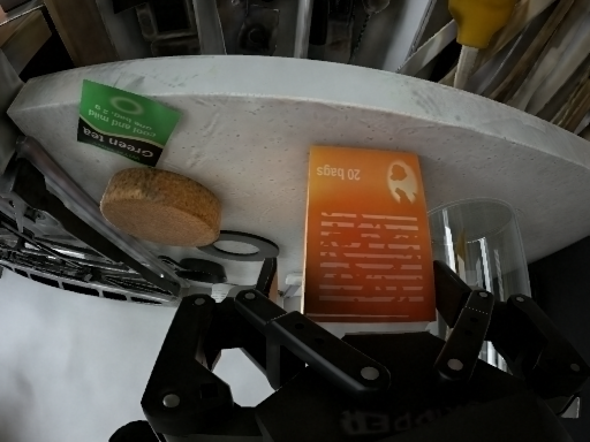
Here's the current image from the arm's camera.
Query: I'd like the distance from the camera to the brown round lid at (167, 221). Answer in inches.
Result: I'd say 9.3 in.
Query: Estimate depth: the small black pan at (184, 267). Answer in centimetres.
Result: 42.9 cm from the camera.
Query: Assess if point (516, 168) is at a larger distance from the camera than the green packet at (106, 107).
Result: yes
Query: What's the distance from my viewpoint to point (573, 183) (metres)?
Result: Around 0.181 m.
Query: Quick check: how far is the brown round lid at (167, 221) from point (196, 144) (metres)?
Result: It's about 0.084 m.
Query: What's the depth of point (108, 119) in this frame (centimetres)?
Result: The depth is 15.1 cm.
